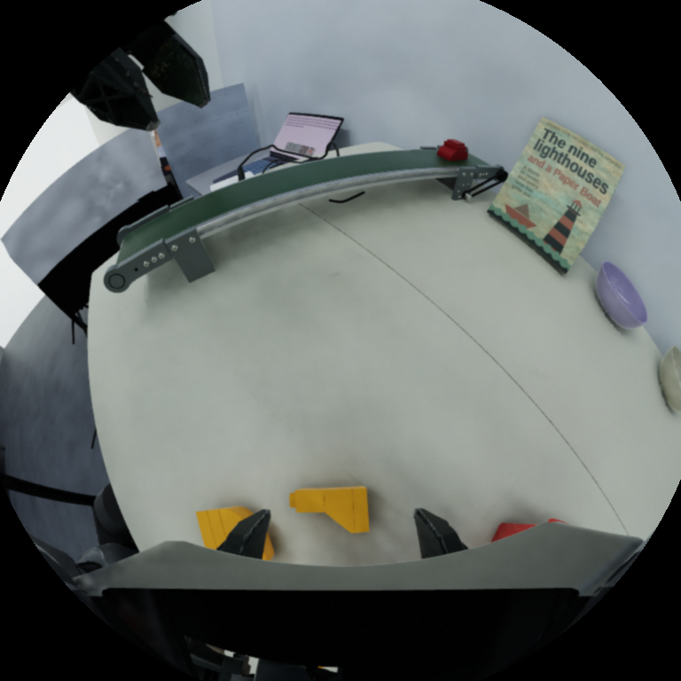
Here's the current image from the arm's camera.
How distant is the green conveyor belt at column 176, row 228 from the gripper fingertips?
32.4 cm.
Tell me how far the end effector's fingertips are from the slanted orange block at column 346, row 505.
4.6 cm.
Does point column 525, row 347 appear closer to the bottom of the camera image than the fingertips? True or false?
False.
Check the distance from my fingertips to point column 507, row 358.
21.8 cm.
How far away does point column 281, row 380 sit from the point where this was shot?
21.3 cm.
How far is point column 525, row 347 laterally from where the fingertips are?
Right 20.1 cm.
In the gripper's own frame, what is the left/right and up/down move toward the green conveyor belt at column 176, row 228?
Left 19.8 cm, up 19.2 cm.
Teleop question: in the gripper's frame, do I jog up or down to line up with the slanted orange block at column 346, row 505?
Down.
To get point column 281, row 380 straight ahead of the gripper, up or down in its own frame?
Up.
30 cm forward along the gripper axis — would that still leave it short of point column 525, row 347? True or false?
False.
